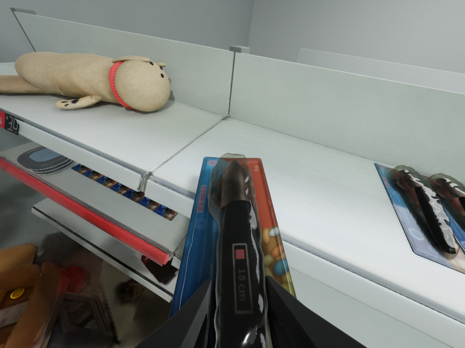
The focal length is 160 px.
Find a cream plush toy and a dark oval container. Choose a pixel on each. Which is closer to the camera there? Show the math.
Cream plush toy: pixel (75, 79), depth ≈ 35.7 cm
Dark oval container: pixel (41, 171), depth ≈ 57.9 cm
Depths: 35.7 < 57.9
Answer: cream plush toy
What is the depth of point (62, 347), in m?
0.715
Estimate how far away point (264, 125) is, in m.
0.432
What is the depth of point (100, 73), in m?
0.361
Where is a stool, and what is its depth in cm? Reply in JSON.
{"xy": [69, 335], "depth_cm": 72.9}
